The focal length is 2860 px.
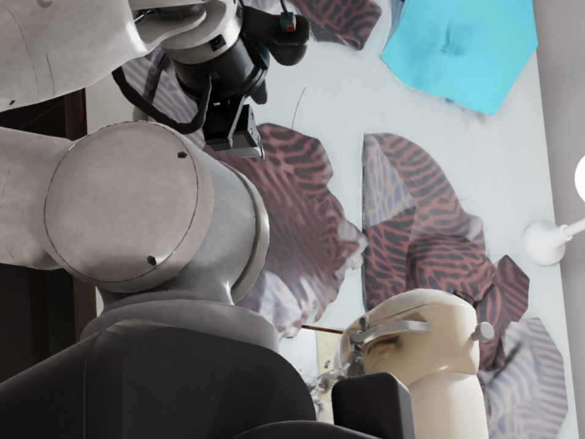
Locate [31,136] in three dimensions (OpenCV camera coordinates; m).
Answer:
(-0.179, -0.057, 1.957)

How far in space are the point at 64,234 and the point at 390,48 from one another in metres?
0.889

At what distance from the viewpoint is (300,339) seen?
8.338ft

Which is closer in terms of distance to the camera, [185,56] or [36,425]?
[36,425]

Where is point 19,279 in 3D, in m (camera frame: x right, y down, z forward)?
(-0.316, 0.069, 3.303)

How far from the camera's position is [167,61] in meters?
2.541

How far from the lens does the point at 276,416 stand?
1812 mm

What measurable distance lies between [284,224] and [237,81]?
0.253 meters

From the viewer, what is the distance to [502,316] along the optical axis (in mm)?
2664

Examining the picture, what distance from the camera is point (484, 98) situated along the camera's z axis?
276.0 cm

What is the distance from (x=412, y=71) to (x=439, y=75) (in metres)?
0.029

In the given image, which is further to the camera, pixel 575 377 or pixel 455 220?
pixel 575 377

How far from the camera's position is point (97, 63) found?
2.161m

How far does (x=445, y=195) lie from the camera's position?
270.3 centimetres

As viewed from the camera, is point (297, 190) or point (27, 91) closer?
point (27, 91)

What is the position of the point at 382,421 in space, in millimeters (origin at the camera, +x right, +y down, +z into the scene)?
(56, 125, 1777)

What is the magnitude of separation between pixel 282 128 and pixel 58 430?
33.49 inches

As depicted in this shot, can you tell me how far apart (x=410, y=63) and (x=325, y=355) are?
327 millimetres

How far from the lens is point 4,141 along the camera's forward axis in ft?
6.405

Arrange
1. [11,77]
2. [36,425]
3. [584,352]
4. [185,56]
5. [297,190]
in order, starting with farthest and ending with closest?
[584,352] > [297,190] > [185,56] > [11,77] > [36,425]

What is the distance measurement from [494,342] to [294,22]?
48.7 cm

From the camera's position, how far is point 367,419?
1780mm

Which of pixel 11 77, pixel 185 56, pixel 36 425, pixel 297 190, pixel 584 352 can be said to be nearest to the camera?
pixel 36 425
